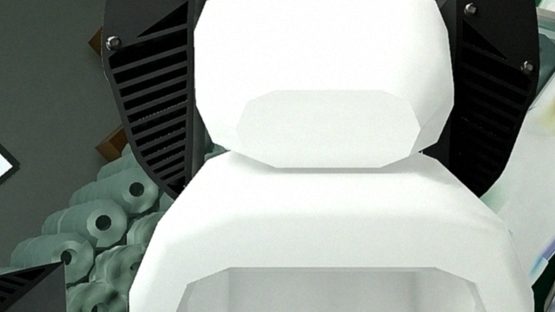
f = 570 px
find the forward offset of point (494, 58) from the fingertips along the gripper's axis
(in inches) Point (494, 58): 1.2 in.
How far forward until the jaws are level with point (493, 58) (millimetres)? I'd say 30 mm.
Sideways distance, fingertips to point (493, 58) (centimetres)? Looks like 4.5 cm right.
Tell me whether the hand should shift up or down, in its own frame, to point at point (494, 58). You'd move up.
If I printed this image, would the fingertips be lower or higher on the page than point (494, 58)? In the image, the fingertips appear lower than point (494, 58).
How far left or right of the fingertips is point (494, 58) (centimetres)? Should be 4.5 cm right.
